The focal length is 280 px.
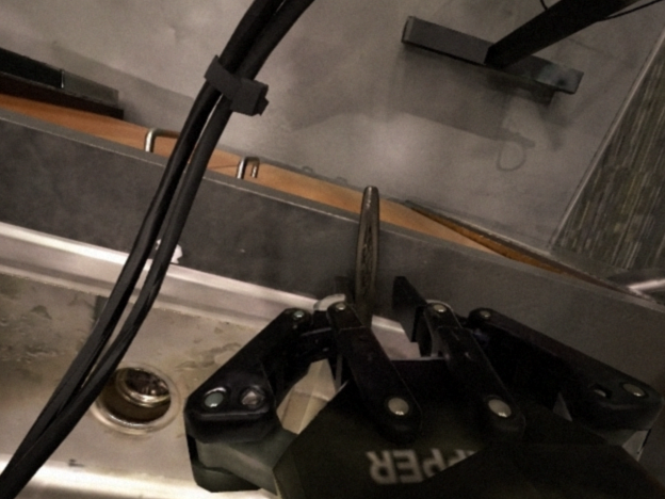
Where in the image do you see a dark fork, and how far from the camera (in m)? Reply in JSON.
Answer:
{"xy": [365, 301], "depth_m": 0.184}

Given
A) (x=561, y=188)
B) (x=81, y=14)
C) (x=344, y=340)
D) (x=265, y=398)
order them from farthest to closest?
(x=561, y=188)
(x=81, y=14)
(x=344, y=340)
(x=265, y=398)

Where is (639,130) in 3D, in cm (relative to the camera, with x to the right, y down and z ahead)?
(111.0, -42.9, 102.3)

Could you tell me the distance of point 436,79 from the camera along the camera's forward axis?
3.059ft

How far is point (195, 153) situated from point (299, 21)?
1.019 m

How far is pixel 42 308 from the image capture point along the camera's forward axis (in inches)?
12.43

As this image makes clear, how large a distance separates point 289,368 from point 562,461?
0.317 feet

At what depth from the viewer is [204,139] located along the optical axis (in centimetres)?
8.9

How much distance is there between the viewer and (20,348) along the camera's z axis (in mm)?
328

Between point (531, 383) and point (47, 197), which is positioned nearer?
point (531, 383)

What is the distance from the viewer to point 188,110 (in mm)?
915

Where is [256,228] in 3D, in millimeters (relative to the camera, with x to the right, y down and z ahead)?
(-46, -13, 172)

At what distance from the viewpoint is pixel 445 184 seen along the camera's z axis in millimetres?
1039

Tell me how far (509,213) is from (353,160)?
64.0 cm

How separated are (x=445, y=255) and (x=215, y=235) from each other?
0.479ft

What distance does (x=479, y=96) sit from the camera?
956mm

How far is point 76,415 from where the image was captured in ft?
0.237

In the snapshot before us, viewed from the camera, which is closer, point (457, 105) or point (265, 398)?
point (265, 398)
